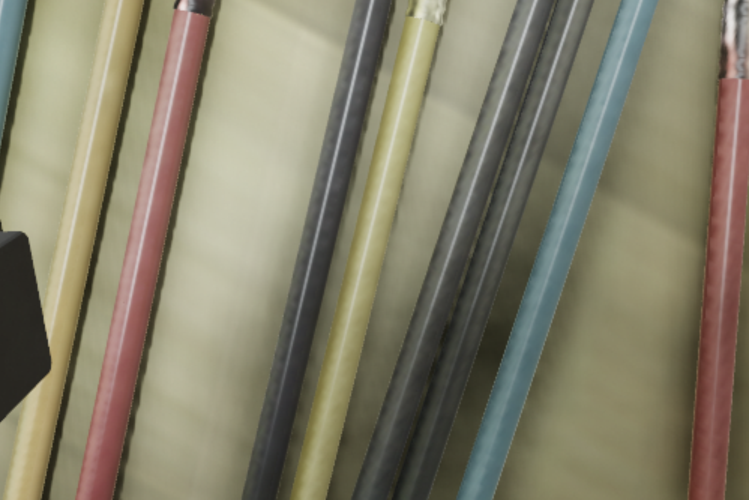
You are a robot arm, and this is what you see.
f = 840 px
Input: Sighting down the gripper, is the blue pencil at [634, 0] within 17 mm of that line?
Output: No
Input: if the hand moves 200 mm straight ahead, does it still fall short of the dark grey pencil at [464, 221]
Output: No
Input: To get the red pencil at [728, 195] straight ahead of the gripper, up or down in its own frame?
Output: Down
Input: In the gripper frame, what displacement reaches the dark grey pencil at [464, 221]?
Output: 4 mm left, then 24 mm down, then 85 mm forward
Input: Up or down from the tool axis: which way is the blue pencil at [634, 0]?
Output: Up
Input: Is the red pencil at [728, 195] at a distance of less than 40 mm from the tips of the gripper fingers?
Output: No
